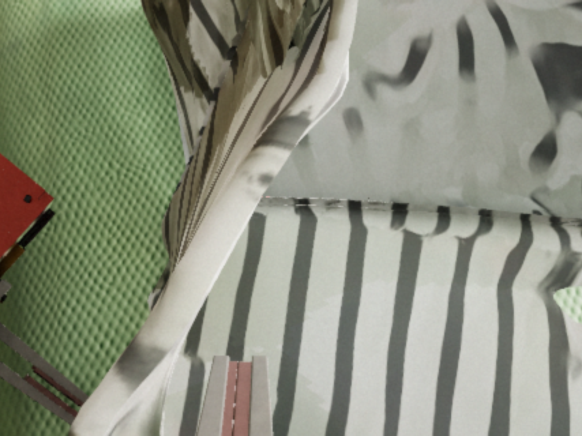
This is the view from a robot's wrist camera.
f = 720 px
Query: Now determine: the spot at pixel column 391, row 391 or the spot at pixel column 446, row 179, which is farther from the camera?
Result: spot at pixel column 446, row 179
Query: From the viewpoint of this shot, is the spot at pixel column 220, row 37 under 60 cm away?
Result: Yep.
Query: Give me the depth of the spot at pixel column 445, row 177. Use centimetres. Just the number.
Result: 48.2
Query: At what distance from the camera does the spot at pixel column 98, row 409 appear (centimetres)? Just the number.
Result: 13.6
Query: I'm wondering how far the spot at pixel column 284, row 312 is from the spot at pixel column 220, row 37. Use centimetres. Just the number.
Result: 16.5
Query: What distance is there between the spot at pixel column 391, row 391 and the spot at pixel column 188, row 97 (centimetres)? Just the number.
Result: 22.1
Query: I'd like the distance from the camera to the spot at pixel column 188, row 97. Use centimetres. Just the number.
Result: 46.2
